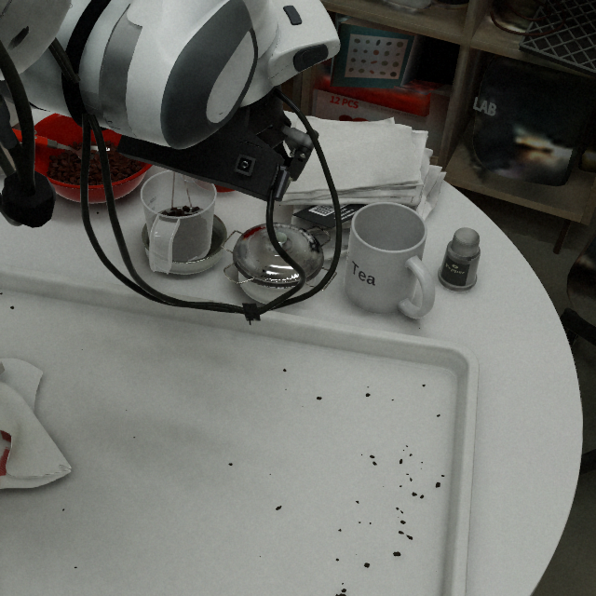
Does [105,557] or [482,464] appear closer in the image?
[105,557]

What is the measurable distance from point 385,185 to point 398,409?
10.93 inches

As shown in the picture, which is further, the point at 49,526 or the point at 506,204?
the point at 506,204

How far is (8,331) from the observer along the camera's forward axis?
102.1 centimetres

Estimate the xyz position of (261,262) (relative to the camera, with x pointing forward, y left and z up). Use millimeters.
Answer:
(1051, 40, 39)

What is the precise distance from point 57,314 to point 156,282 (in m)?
0.12

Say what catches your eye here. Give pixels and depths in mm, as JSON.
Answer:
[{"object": "grey mug", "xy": [387, 260], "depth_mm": 1017}, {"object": "small grey shaker", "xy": [454, 276], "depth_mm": 1095}]

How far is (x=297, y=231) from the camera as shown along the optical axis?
1.09 meters

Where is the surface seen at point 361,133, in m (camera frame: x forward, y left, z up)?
(1.186, -0.078, 0.201)

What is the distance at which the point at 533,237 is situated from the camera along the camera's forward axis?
226.9 cm

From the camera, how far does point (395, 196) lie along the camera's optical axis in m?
1.12

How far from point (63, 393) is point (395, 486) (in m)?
0.34

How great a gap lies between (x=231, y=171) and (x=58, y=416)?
1.127 ft

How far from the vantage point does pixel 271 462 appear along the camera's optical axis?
0.93 metres

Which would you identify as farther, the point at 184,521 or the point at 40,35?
the point at 184,521

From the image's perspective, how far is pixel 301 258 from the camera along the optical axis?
105.8 centimetres

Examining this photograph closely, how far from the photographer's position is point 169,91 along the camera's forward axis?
62.6 centimetres

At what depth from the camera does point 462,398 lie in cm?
97.3
